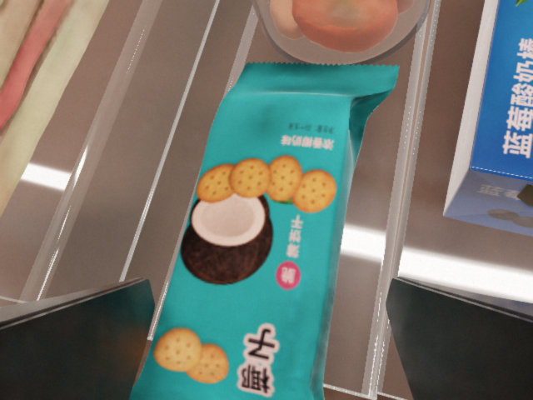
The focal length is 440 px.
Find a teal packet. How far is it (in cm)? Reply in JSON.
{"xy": [266, 328], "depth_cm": 11.8}
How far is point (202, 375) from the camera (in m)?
0.12
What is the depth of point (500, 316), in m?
0.07
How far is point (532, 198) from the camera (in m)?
0.17
